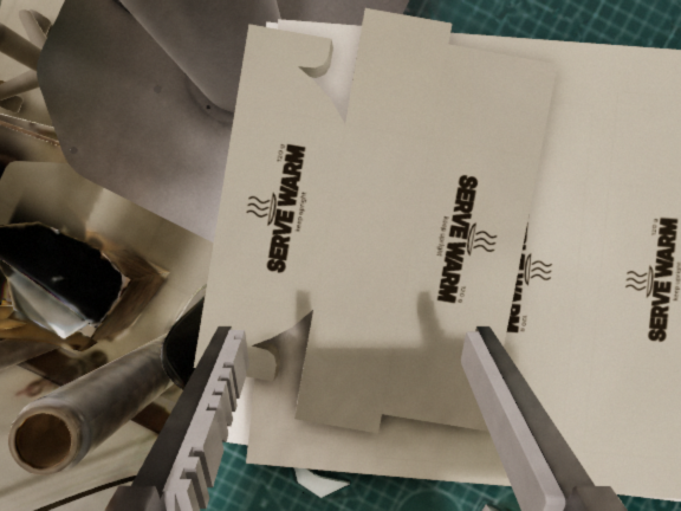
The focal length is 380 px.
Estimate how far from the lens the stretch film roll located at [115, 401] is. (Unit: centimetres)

approximately 58.2 cm

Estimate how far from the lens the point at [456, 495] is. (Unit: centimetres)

approximately 25.2 cm

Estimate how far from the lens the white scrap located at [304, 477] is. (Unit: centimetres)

approximately 24.9 cm

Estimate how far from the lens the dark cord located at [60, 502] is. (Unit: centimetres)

approximately 55.2 cm

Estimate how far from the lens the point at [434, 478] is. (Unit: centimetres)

approximately 23.5 cm

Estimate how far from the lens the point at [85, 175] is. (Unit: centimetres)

approximately 63.4 cm

